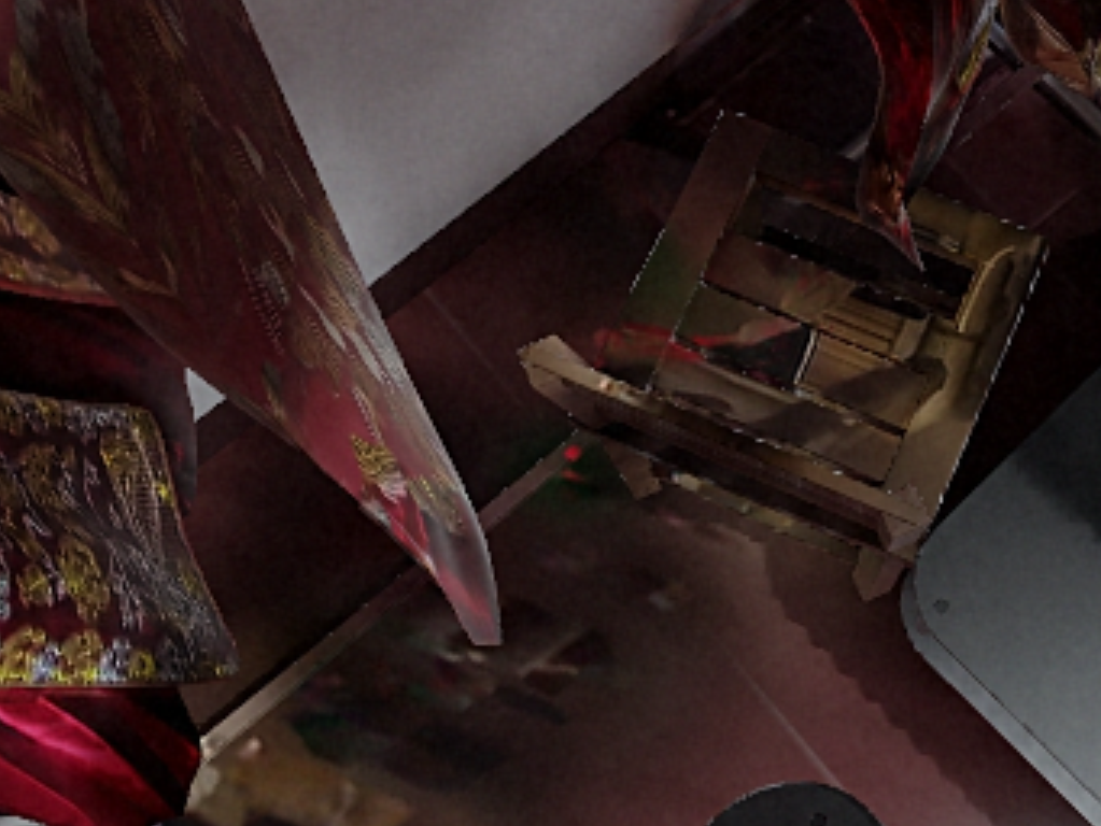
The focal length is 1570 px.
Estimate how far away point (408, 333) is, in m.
1.924
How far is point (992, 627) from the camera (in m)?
1.411
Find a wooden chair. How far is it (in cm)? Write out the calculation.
Location: (640, 356)
Edge pixels: (636, 281), (973, 425)
Apparent span = sqrt((973 - 636)**2 + (425 - 281)**2) = 366 px
Real span ~ 34.9 cm
Depth = focal length * real span / apparent span = 1570 * 34.9 / 366 = 149.7 cm
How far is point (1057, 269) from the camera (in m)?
1.896
